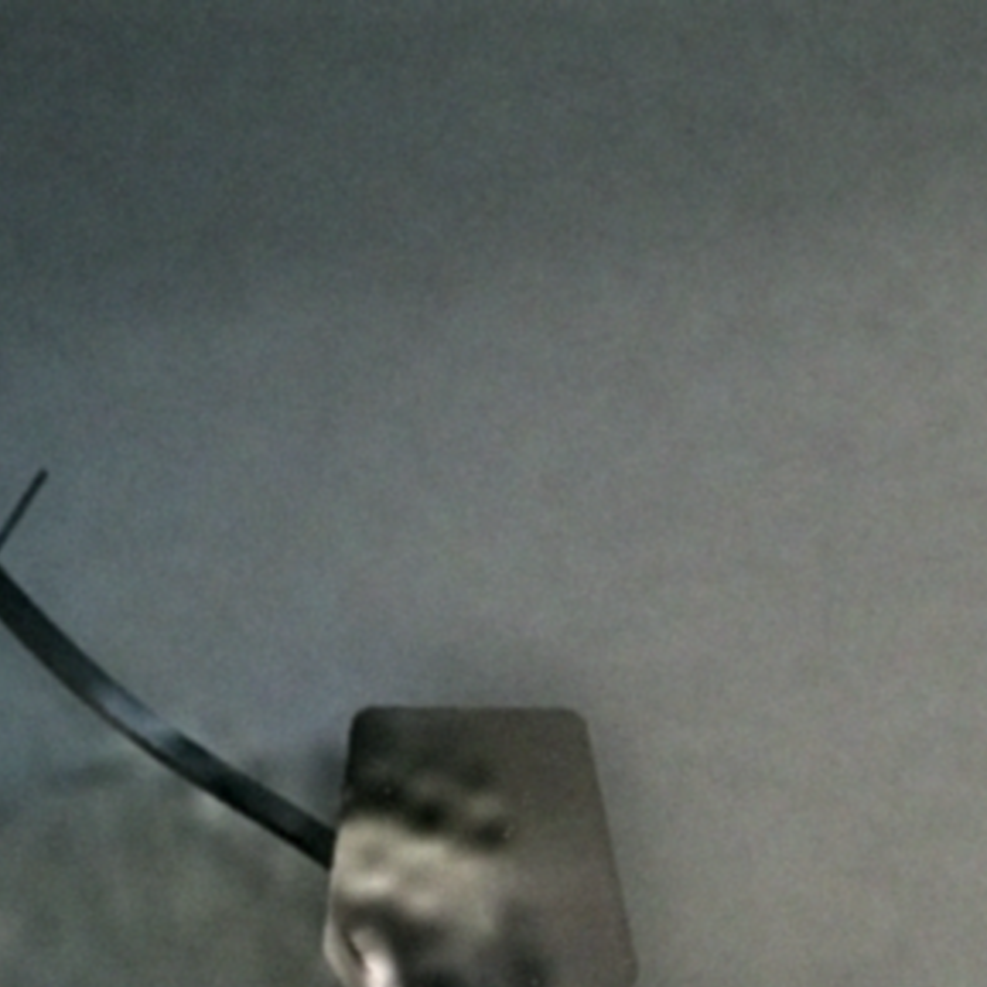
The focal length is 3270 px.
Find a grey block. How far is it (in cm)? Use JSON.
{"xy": [449, 923], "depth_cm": 54.1}
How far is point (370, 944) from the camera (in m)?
0.54
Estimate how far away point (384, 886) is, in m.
0.54
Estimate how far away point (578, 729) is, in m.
0.56
